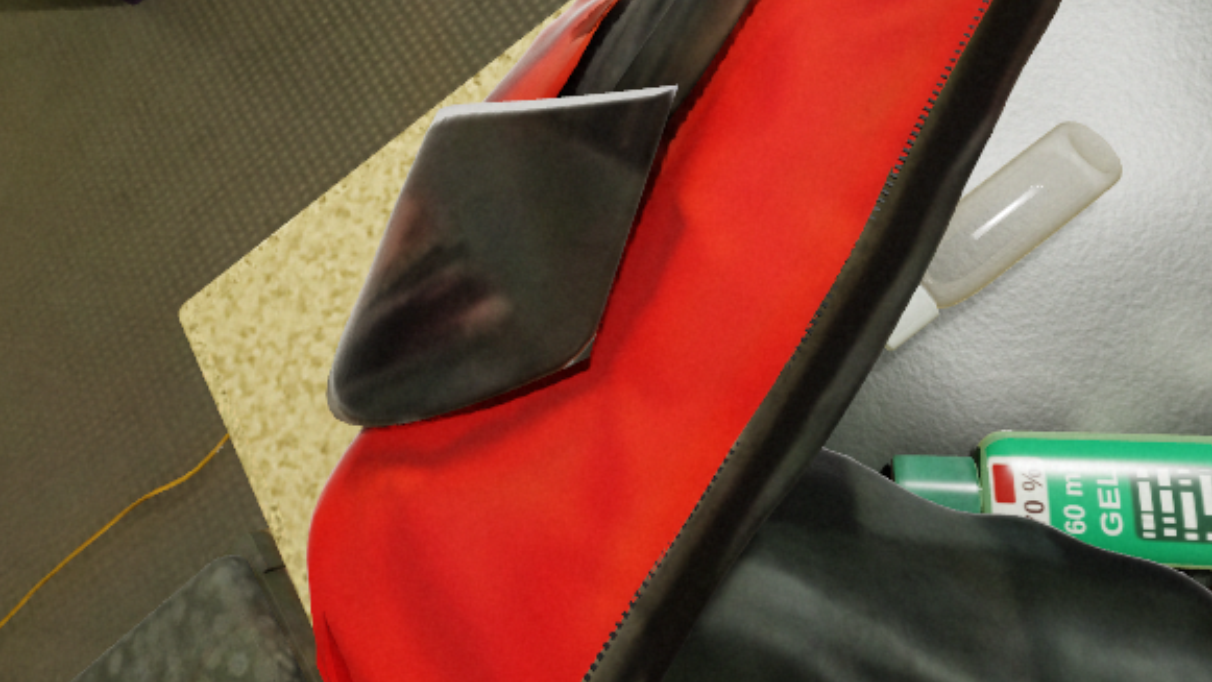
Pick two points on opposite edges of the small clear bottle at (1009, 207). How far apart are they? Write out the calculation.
Physical span ≈ 2.7 cm
Edges: (986, 178), (1038, 245)
Span in the image = √((1038 - 986)² + (245 - 178)²) = 85 px
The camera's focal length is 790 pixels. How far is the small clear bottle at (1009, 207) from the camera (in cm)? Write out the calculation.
Distance = focal length · physical span / span in the image = 790 · 2.7 / 85 = 25.1 cm
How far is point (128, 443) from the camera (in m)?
1.431
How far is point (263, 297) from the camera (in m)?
0.377
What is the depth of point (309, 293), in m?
0.370
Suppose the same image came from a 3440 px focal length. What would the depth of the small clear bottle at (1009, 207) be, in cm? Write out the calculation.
Distance = focal length · physical span / span in the image = 3440 · 2.7 / 85 = 109.3 cm
